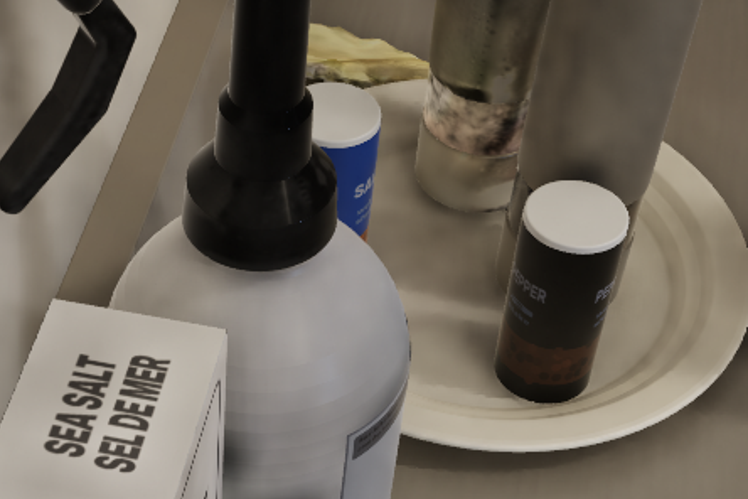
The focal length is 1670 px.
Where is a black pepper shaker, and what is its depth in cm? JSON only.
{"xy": [550, 316], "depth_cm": 64.2}
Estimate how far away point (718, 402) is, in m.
0.69
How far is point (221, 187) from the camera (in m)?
0.49
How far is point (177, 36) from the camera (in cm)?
69.2
